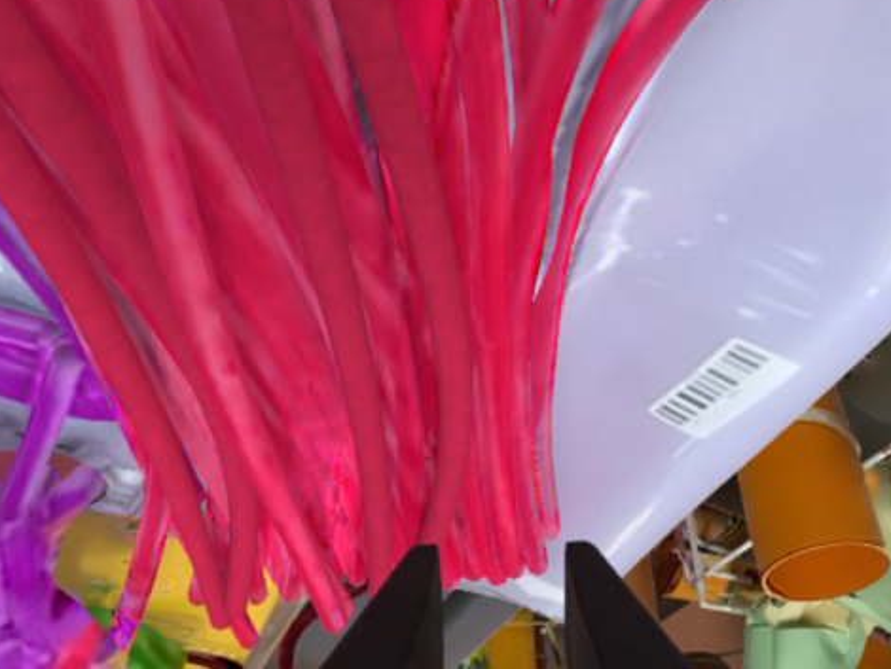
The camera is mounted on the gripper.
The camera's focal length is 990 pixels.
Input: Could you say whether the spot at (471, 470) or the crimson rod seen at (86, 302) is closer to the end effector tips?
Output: The crimson rod seen at (86, 302)
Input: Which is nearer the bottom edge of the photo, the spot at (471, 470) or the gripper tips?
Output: The gripper tips
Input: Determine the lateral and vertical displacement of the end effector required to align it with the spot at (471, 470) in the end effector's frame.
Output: Left 6 mm / down 65 mm
